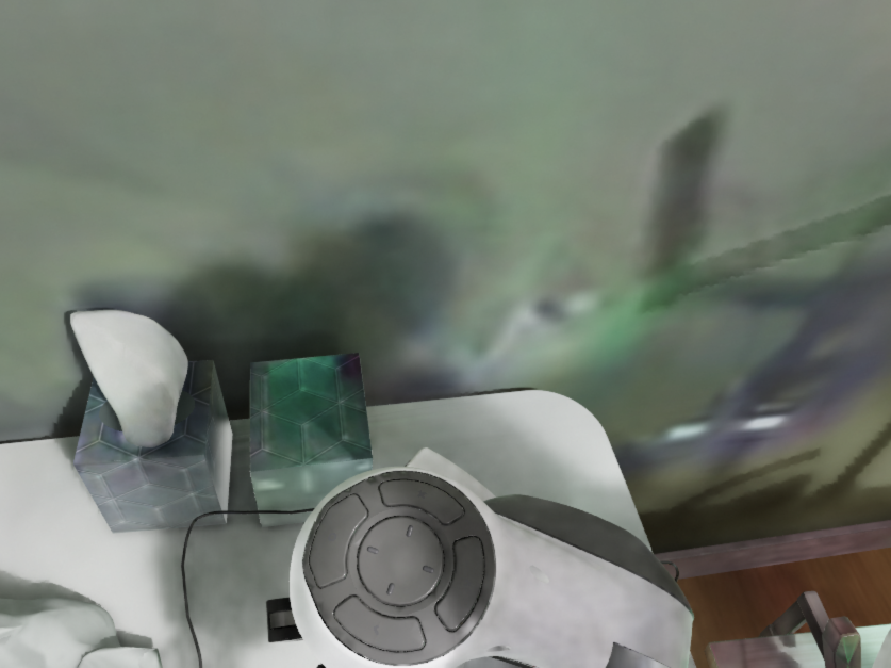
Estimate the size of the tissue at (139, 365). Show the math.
Actual size ≈ 12.7 cm
Edge pixels: (112, 310), (173, 432)
Apparent size = √((173 - 112)² + (432 - 310)²) = 136 px
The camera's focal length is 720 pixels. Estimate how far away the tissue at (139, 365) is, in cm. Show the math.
Depth = focal length × actual size / apparent size = 720 × 12.7 / 136 = 67.2 cm
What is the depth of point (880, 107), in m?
0.66
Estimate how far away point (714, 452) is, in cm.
111.5
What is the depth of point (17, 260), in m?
0.63
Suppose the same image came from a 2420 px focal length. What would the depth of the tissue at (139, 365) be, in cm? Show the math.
Depth = focal length × actual size / apparent size = 2420 × 12.7 / 136 = 226.0 cm
